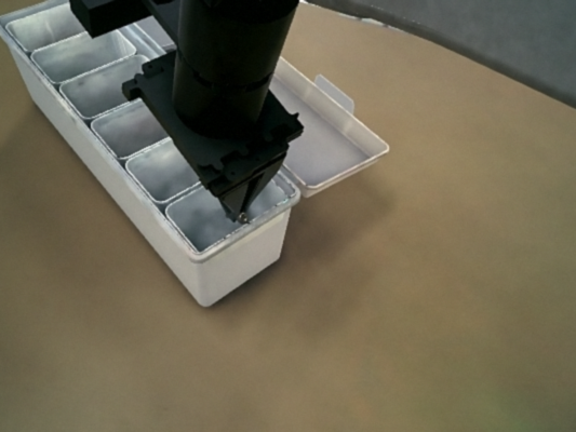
The depth of the white box at pixel (x=324, y=146) is 0.507 m.
Between the surface at (x=533, y=228) and the surface at (x=149, y=427), the one that comes first in depth is the surface at (x=149, y=427).
Checking the surface at (x=510, y=225) against the surface at (x=14, y=297), the farther from the camera turns out to be the surface at (x=510, y=225).
The camera depth at the surface at (x=403, y=214) is 0.556 m.
The nearer to the camera, of the surface at (x=134, y=352) and the surface at (x=151, y=133), is the surface at (x=134, y=352).
From the surface at (x=510, y=225) to the white box at pixel (x=324, y=146) it is 0.222 m.
